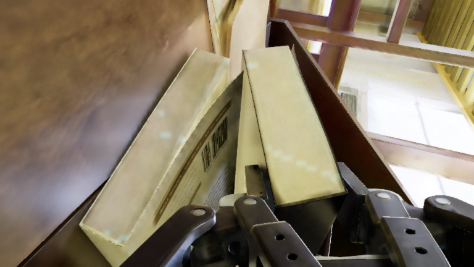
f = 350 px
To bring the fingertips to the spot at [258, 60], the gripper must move 0.014 metres left, 0.057 metres up and 0.043 metres forward.
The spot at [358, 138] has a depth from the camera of 0.471 metres.
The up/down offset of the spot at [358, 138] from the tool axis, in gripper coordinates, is 0.066 metres down.
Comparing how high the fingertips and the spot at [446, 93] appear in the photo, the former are lower.
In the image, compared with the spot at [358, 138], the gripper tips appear lower.
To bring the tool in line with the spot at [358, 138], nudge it right.
